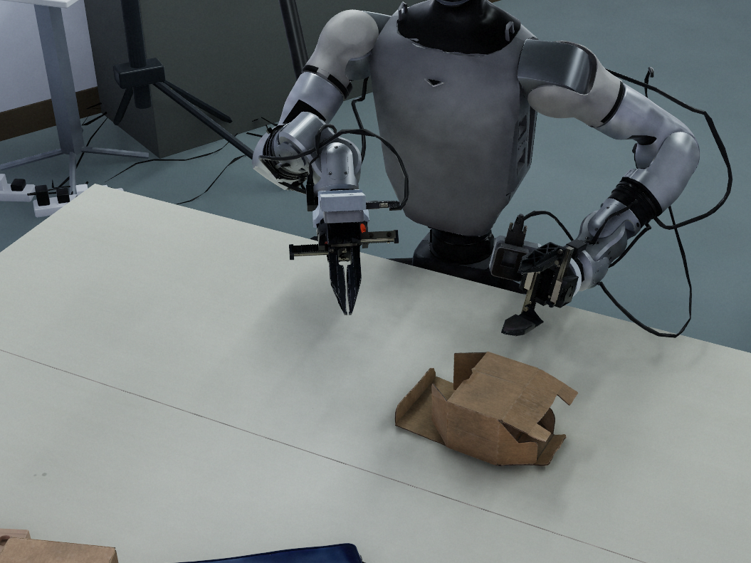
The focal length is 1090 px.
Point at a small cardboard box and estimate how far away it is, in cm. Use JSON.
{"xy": [483, 427], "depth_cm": 116.1}
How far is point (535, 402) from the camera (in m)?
1.172
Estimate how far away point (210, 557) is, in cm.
107.9
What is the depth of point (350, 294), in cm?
119.1
